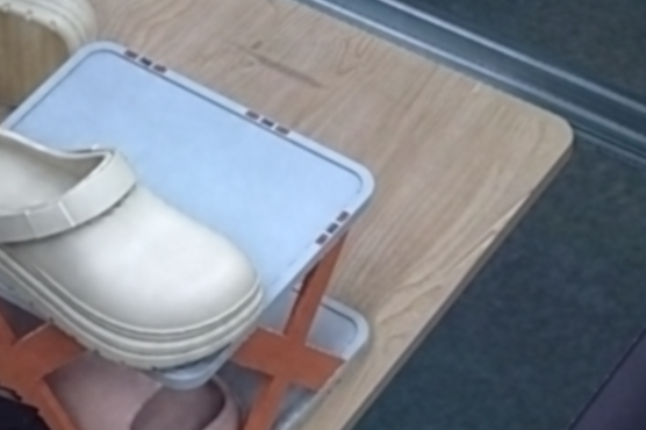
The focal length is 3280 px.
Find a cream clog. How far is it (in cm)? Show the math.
Pixel: (11, 199)
Edges: (40, 312), (137, 180)
Span in the image = √((137 - 40)² + (312 - 180)²) = 164 px
True span ≈ 11.5 cm
Depth = focal length × true span / span in the image = 3280 × 11.5 / 164 = 230.0 cm
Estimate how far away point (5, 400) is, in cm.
218.3
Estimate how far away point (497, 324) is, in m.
3.330
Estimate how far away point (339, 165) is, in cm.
236.2
